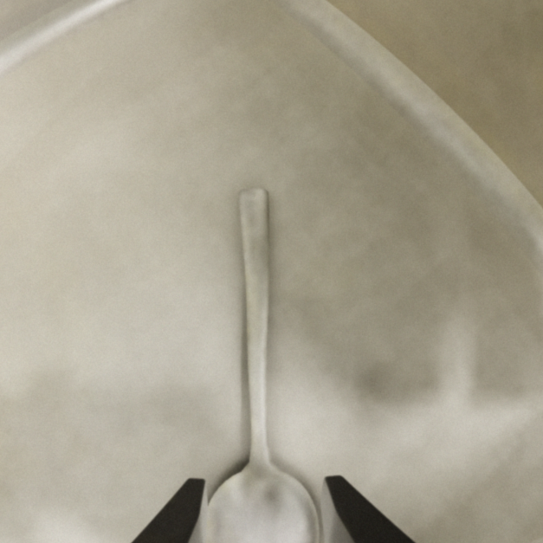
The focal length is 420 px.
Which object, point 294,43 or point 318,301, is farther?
point 294,43

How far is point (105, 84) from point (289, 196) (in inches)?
4.07

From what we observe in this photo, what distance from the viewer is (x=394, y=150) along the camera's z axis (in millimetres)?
166

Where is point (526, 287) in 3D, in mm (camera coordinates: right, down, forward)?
(104, 10, 152)

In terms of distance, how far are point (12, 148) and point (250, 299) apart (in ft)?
0.427

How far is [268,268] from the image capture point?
151 mm

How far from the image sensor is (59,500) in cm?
12.9

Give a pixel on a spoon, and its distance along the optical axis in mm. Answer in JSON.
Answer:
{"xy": [255, 532], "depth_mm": 120}

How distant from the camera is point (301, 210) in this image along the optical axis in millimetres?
159

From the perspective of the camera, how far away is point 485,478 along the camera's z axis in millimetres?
134

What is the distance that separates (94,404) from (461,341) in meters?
0.135

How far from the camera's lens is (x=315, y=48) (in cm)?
17.9

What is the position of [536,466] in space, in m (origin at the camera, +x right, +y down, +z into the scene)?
(0.104, 0.081, 0.134)

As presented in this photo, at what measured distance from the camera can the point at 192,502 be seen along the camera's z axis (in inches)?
3.13

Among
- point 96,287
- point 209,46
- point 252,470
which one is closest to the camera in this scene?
point 252,470

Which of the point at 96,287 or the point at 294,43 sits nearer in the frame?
the point at 96,287

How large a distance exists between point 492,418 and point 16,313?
0.612 feet

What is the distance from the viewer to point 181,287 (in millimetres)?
151
